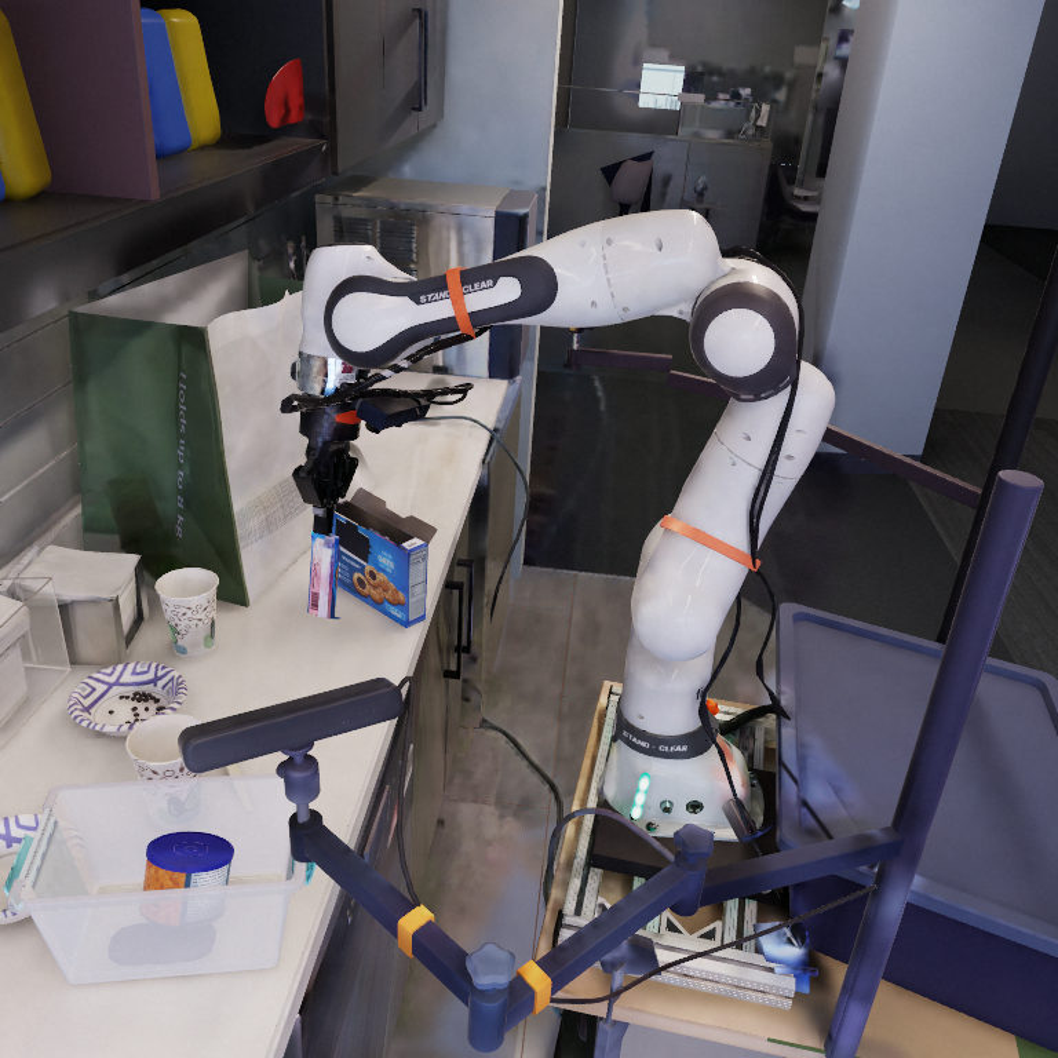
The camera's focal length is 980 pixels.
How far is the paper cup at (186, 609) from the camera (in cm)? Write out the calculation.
Real size ≈ 13.5 cm
Edges: (186, 567), (186, 658)
Size in the image = 658 − 567 = 91 px
Distance = focal length × real size / size in the image = 980 × 13.5 / 91 = 145.4 cm
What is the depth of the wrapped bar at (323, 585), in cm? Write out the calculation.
Real size ≈ 11.0 cm
Edges: (323, 534), (323, 616)
Size in the image = 616 − 534 = 82 px
Distance = focal length × real size / size in the image = 980 × 11.0 / 82 = 131.5 cm
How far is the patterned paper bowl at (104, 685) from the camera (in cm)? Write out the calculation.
Real size ≈ 14.7 cm
Edges: (75, 721), (177, 671)
Size in the image = √((177 − 75)² + (721 − 671)²) = 114 px
Distance = focal length × real size / size in the image = 980 × 14.7 / 114 = 126.4 cm
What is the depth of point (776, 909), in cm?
125.6
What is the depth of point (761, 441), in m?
1.052
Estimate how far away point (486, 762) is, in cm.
258.3
